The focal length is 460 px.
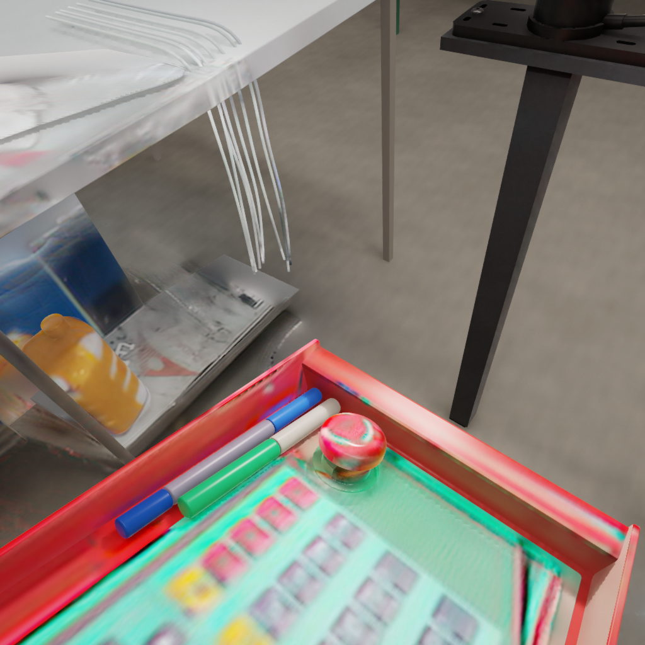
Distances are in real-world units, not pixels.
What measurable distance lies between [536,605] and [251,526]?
0.13m

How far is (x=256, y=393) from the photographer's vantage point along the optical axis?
0.26 metres

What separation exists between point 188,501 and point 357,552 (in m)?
0.08

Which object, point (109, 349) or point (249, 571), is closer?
point (249, 571)

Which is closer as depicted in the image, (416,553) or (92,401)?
(416,553)

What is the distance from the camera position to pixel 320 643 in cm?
17.9

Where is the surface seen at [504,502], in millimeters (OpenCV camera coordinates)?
(93, 92, 237)

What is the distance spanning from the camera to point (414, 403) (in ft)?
0.86

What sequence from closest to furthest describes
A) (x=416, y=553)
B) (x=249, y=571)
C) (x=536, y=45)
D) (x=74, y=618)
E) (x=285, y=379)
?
(x=74, y=618) → (x=249, y=571) → (x=416, y=553) → (x=285, y=379) → (x=536, y=45)

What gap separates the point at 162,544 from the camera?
0.20m

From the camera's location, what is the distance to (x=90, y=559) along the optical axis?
7.51 inches

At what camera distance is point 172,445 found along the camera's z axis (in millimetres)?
219

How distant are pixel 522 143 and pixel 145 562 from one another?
513 millimetres

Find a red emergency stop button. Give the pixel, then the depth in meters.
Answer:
(354,431), 0.245 meters

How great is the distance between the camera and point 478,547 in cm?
22.9

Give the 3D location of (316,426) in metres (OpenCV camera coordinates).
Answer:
(-0.004, 0.061, 0.272)

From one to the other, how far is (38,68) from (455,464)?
0.73 m

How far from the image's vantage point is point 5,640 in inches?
6.39

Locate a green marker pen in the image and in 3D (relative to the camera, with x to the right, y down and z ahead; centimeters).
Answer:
[234, 475], at (-4.3, 7.5, 22.7)
